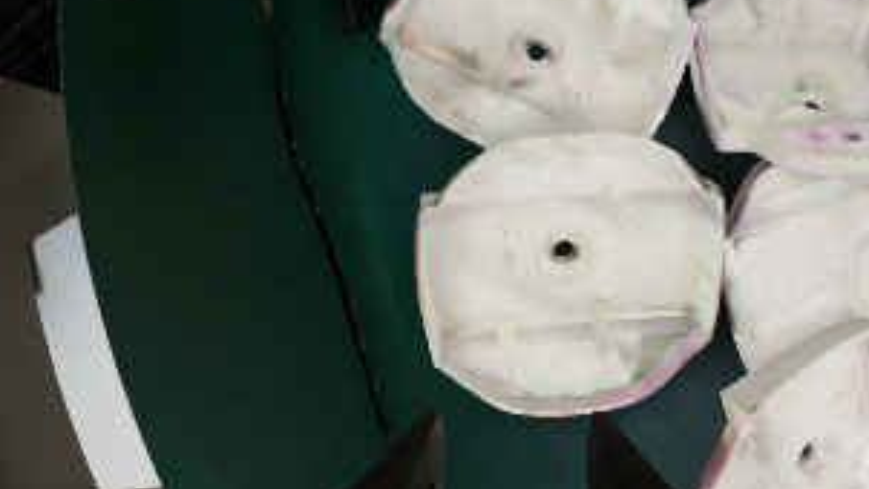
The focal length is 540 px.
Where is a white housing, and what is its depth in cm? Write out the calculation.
Location: (631, 340)
Edges: (415, 274), (725, 274)
Apparent span = 725 − 415 = 310 px
True span ≈ 11.3 cm
Distance from the camera = focal length × true span / apparent span = 540 × 11.3 / 310 = 19.7 cm
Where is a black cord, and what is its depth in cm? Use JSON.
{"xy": [320, 228], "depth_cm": 21.7}
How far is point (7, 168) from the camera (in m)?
1.027
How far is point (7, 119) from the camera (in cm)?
103.0
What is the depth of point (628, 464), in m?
0.078
